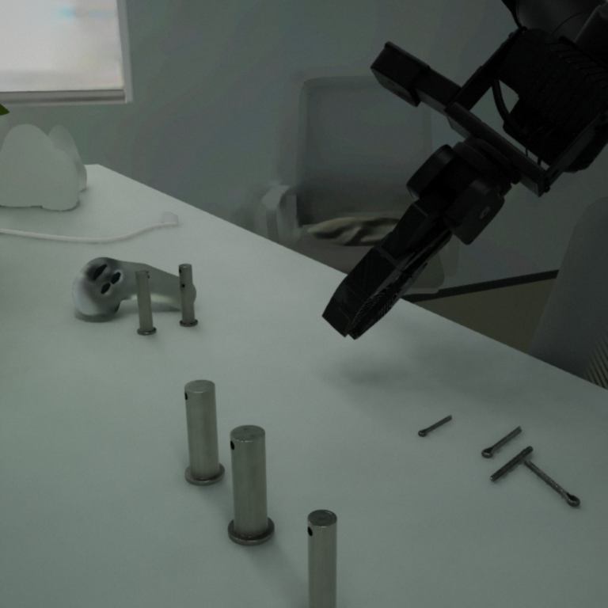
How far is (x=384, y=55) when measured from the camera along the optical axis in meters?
0.593

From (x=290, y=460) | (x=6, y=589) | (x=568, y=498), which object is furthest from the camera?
(x=290, y=460)

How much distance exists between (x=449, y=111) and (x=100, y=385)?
365 mm

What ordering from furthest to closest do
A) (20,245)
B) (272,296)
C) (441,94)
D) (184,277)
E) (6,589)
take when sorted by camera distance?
(20,245), (272,296), (184,277), (441,94), (6,589)

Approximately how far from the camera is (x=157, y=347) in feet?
2.318

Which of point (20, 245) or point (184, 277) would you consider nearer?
point (184, 277)

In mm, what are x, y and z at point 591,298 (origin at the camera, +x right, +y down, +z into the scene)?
(262, -5, 668)

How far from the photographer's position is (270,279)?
921mm

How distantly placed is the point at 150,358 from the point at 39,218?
2.387ft

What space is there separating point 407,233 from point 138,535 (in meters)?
0.285

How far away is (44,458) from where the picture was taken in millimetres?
509

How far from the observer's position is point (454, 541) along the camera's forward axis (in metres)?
0.417

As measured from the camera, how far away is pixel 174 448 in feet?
1.708

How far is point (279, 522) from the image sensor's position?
0.435 meters

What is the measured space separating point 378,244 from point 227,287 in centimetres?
35.8

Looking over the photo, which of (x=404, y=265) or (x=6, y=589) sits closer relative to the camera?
(x=6, y=589)

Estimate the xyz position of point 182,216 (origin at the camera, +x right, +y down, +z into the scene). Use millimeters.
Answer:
(-217, -156, 1306)

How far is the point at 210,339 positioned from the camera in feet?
2.380

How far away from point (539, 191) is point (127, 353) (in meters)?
0.395

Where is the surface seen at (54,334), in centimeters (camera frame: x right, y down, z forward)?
(-25.3, 3.1, 74.2)

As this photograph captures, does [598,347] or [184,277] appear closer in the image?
[598,347]

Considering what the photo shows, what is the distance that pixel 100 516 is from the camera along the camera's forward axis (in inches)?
17.45

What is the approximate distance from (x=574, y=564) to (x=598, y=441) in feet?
0.491
